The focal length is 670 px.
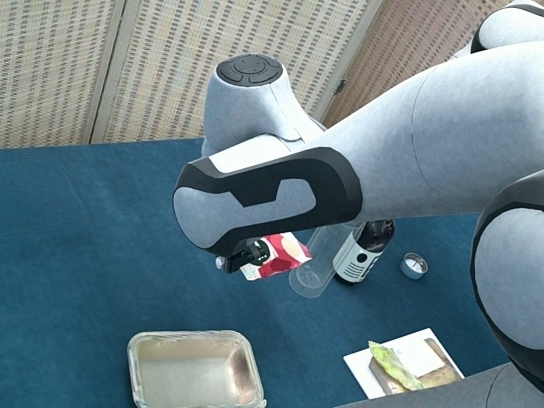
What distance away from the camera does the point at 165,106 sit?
1.526 metres

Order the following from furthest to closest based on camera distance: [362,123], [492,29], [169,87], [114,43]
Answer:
[169,87] → [114,43] → [492,29] → [362,123]

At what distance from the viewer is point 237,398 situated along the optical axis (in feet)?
3.235

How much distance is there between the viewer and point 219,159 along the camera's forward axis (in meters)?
0.643

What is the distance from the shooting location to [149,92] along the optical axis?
1.495 meters

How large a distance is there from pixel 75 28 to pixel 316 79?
0.528 metres

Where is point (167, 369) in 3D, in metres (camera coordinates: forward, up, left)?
(0.979, -0.241, 0.153)

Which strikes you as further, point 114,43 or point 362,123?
point 114,43

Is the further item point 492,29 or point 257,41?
point 257,41

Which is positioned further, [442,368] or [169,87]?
[169,87]

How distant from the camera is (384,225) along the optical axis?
3.764ft

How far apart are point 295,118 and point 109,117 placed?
954mm

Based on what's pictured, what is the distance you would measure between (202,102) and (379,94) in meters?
0.622

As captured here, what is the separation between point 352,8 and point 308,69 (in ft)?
0.556

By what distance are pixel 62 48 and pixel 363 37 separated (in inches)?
24.36

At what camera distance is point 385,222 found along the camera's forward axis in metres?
1.148

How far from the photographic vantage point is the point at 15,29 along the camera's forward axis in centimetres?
117.9

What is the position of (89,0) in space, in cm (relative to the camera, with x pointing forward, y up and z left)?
(126.7, 38.4, 34.3)

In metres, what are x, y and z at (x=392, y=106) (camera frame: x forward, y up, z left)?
(0.471, 0.068, -0.085)

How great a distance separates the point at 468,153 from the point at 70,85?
3.729 ft

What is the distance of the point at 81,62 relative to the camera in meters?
1.367

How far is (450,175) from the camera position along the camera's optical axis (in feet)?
1.418

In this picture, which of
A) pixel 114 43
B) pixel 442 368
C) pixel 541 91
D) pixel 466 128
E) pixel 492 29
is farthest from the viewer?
pixel 114 43
